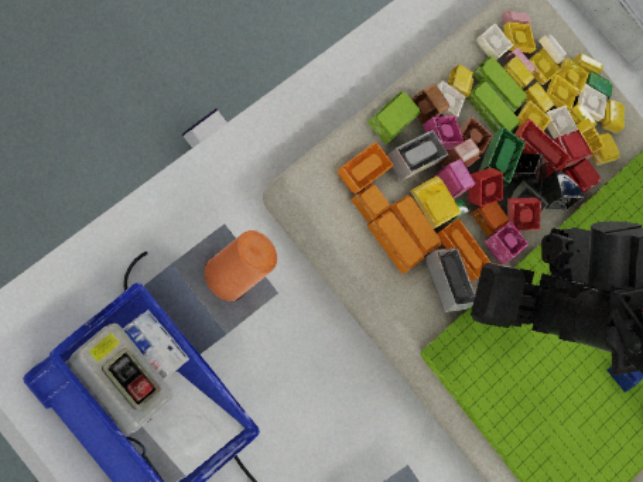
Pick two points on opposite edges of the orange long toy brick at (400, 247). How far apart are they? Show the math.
Actual size ≈ 6.3 cm
Edge pixels: (378, 217), (413, 265)
Size in the image = √((413 - 378)² + (265 - 217)²) = 59 px
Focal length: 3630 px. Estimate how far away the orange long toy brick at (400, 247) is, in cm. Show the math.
Distance = focal length · actual size / size in the image = 3630 · 6.3 / 59 = 387.6 cm
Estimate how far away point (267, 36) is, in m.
5.011
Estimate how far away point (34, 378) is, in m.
3.532
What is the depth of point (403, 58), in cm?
406.4
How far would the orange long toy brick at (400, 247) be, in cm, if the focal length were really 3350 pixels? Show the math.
Distance = focal length · actual size / size in the image = 3350 · 6.3 / 59 = 357.7 cm
